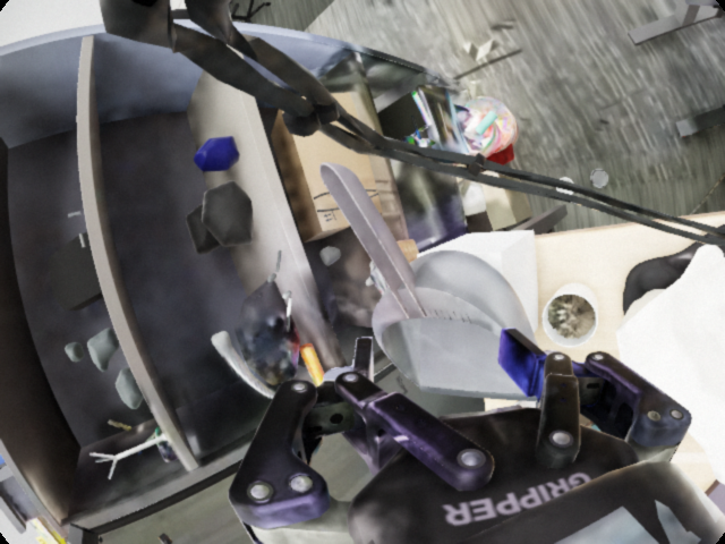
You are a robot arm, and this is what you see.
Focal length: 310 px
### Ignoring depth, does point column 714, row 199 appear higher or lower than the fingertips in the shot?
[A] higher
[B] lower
A

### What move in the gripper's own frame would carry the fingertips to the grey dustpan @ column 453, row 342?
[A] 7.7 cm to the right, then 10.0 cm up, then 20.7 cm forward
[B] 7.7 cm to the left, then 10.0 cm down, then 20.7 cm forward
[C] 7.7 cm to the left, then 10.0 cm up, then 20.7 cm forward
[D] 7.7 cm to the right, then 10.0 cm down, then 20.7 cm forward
D

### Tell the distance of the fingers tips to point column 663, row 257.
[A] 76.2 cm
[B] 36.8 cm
B

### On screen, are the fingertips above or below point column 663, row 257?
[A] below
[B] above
A

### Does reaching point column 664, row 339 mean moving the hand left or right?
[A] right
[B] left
A

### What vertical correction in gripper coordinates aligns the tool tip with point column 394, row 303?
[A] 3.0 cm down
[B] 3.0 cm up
A

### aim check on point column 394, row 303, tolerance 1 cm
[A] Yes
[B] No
B

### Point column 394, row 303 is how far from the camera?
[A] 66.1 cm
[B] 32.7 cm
B

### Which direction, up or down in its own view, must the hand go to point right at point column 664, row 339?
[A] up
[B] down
B

